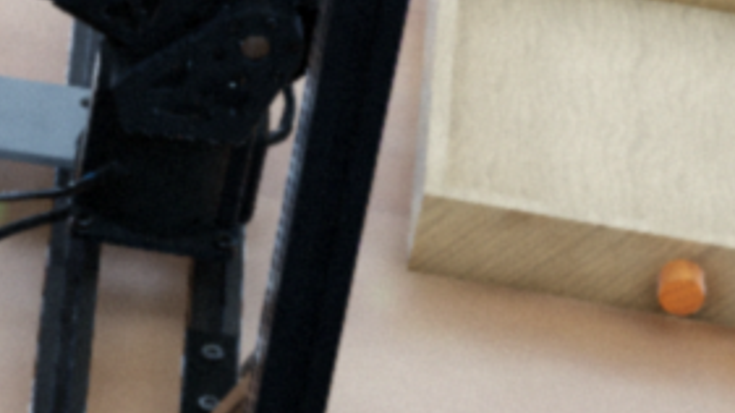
Measured from the camera, the box at (723,132) is 172 cm away.
Between point (425,64) and the box at (723,132), the distance is 13 cm.
Point (474,124) appears at a camera distance of 169 cm.
The camera is separated from point (160,113) by 148 cm.
From where the picture was taken, point (98,260) is about 154 cm away.
Along the camera's viewing axis, point (17,66) is 167 cm out.
